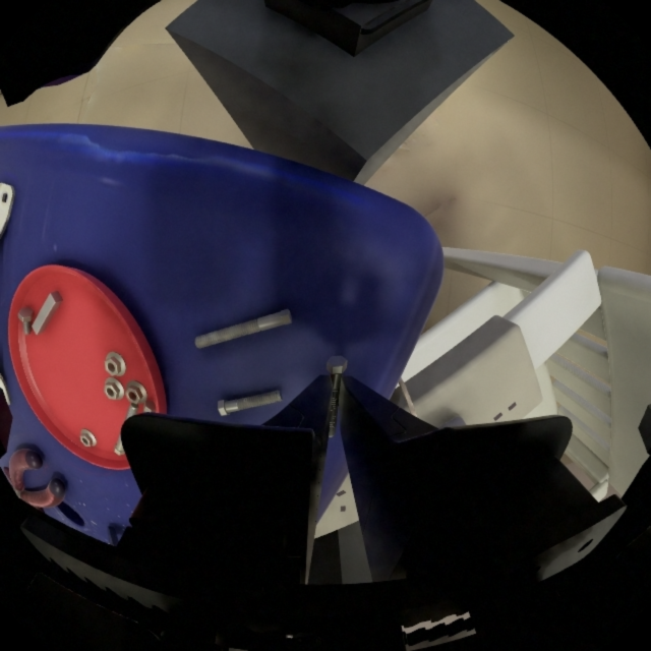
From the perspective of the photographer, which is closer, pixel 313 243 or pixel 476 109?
pixel 313 243

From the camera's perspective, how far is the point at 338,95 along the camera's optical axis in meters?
0.102

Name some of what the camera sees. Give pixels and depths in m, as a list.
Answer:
- silver bolt (243, 402): 0.132 m

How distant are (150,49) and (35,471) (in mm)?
1224

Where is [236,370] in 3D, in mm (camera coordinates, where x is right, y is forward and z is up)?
(-42, 134, -21)

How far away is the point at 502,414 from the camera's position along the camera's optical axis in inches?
8.04

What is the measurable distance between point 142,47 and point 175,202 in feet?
3.895

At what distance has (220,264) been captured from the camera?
0.120 meters

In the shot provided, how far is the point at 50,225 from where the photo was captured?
4.21 inches

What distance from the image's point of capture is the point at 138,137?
0.104m

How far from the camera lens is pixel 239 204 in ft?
0.371

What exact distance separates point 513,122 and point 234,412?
3.757ft

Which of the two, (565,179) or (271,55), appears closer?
(271,55)

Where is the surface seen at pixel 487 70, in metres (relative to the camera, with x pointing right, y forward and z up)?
(0.560, 0.631, 0.879)

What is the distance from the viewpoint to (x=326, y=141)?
12.5 cm

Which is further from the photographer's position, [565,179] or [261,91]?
[565,179]

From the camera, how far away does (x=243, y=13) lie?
84mm

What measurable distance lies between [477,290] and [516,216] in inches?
11.63
